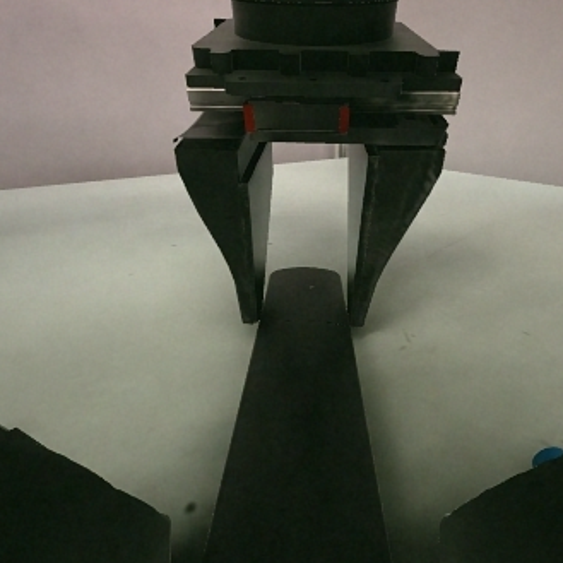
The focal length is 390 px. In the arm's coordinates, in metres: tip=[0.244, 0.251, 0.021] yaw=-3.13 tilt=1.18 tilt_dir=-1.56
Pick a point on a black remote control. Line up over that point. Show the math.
Black remote control: at (324, 471)
Spot straight below the gripper: (304, 532)
Gap right in the image ≈ 0.005 m
Gap up in the image ≈ 0.009 m
Image right, in the arm's axes = (cos(yaw), sin(yaw)) = (cos(-3.13), sin(-3.13)) = (-1.000, -0.012)
Image up, in the arm's axes = (-sin(yaw), cos(yaw)) = (0.012, -1.000)
Move = gap right × image right + gap up × image up = 0.005 × (-1.000, -0.012) + 0.009 × (0.012, -1.000) = (-0.005, -0.009) m
New position = tip + move = (0.244, 0.251) + (-0.005, -0.009) = (0.239, 0.242) m
Distance to move = √((-0.005)² + (-0.009)²) = 0.010 m
Lined up before moving (within 0.02 m)? 0.010 < 0.02, so yes
